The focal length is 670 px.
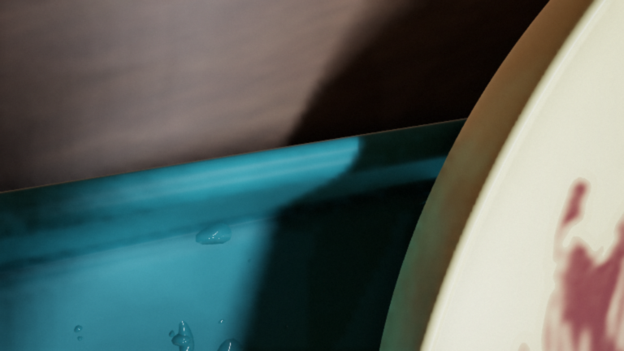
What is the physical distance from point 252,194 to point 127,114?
0.023m

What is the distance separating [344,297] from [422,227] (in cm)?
3.3

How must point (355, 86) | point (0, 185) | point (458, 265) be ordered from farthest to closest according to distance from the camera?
point (355, 86), point (0, 185), point (458, 265)

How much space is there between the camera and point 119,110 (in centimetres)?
9.6

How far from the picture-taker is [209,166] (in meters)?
0.083

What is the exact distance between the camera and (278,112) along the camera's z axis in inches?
4.19

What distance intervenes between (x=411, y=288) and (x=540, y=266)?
0.036 m

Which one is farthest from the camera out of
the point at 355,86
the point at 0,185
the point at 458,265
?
the point at 355,86

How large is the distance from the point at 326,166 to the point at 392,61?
0.033m

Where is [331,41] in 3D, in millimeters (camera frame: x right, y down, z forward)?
(3, -22, 109)

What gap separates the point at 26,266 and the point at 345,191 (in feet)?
0.154

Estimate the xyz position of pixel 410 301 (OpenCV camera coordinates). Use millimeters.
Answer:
(11, 14, 77)

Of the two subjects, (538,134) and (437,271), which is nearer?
(437,271)

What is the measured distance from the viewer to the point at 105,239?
0.091 metres

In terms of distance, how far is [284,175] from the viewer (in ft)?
0.285

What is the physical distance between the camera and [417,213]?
0.379ft

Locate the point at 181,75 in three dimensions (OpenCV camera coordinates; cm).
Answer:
(-1.9, -1.5, 9.9)

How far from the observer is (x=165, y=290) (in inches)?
3.87

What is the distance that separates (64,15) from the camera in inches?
3.61

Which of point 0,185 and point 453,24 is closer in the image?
point 0,185

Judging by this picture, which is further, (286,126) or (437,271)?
(286,126)

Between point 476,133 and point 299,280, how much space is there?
43mm

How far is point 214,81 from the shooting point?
10.2cm
